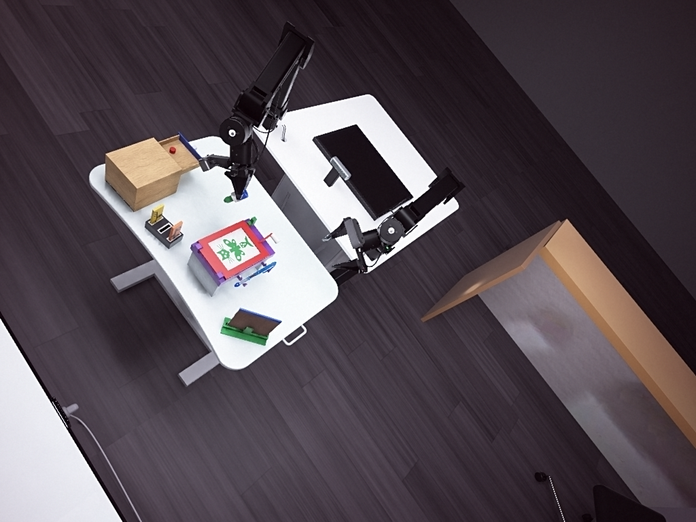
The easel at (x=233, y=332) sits 3.6 feet from the camera.
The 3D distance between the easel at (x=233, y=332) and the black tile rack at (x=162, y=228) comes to 1.2 feet.
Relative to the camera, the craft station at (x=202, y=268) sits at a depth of 3.6 feet.
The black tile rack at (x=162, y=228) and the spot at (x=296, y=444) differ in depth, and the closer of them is the black tile rack at (x=162, y=228).
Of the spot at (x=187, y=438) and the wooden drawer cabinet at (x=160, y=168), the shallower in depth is the wooden drawer cabinet at (x=160, y=168).
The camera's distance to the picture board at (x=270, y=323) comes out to 3.5 feet.
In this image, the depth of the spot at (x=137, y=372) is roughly 5.0 feet.
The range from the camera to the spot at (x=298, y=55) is 3.4 feet.
